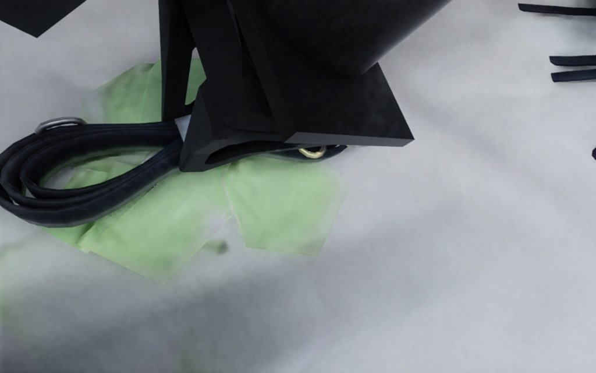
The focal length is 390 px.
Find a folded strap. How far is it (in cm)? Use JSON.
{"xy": [66, 145], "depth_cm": 18.1}
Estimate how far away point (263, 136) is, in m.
0.137
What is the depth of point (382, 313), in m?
0.224
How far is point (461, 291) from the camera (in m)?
0.242
